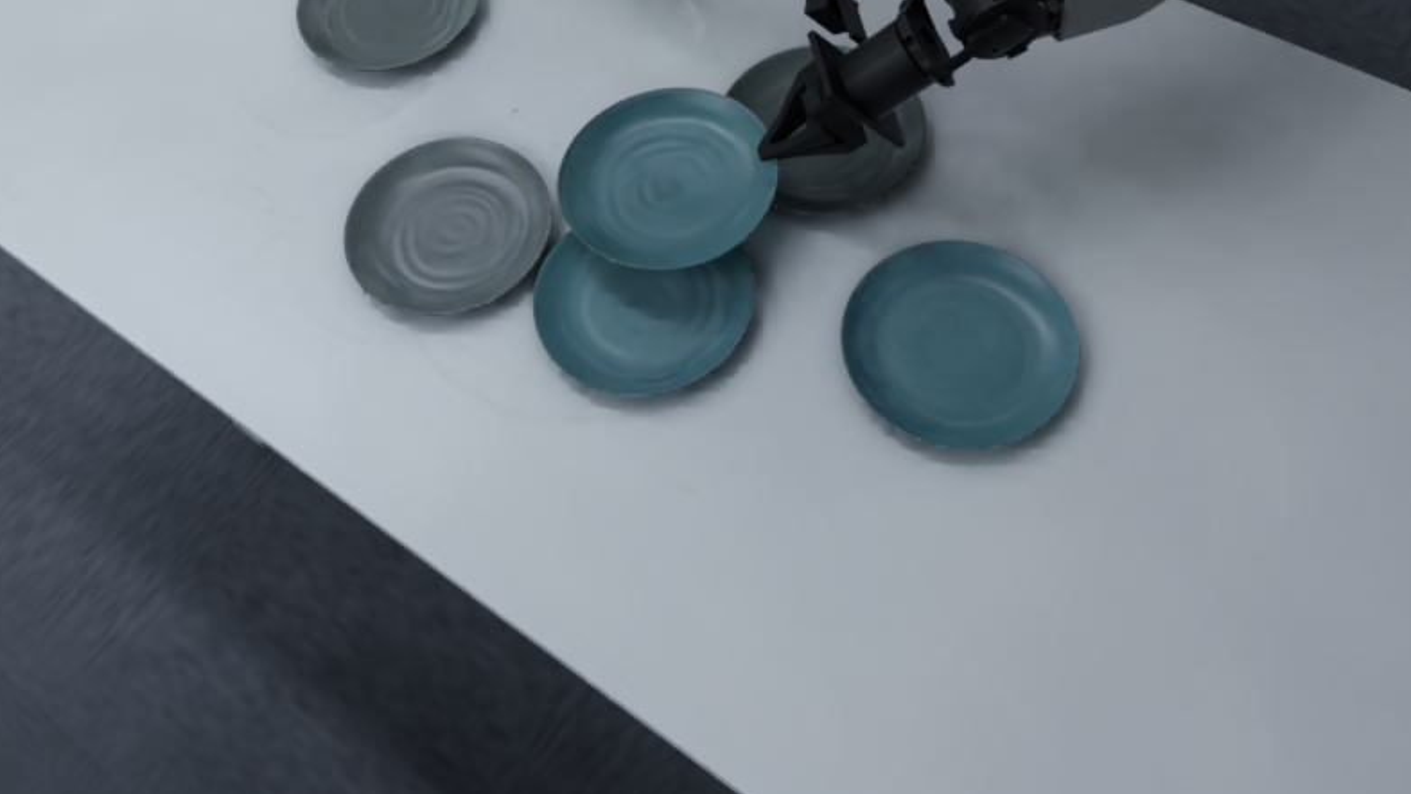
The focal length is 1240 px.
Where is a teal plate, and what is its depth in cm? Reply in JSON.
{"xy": [622, 194], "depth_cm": 104.0}
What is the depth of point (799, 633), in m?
0.892
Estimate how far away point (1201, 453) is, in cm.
92.7
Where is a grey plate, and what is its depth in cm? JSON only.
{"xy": [465, 203], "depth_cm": 110.3}
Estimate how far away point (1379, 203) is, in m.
1.015
